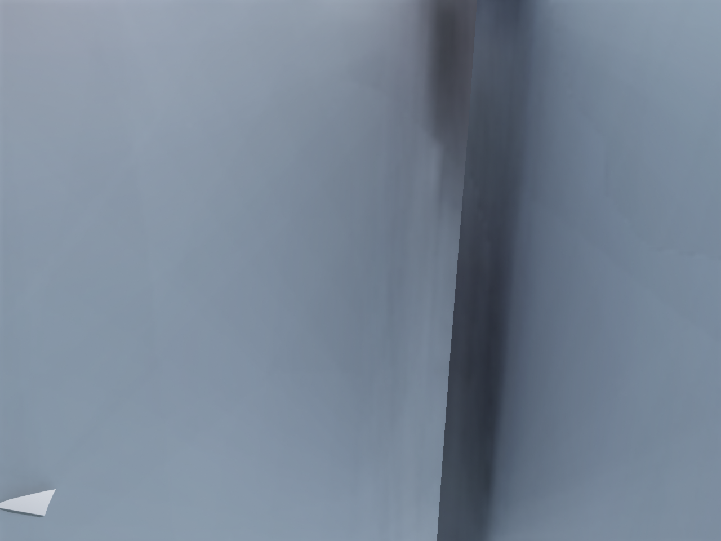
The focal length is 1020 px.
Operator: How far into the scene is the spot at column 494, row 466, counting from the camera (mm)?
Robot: Approximately 525 mm.
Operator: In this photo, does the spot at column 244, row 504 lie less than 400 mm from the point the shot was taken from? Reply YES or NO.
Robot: NO.
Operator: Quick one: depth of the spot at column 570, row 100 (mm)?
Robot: Approximately 445 mm.
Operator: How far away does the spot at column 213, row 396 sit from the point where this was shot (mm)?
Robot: Approximately 509 mm.
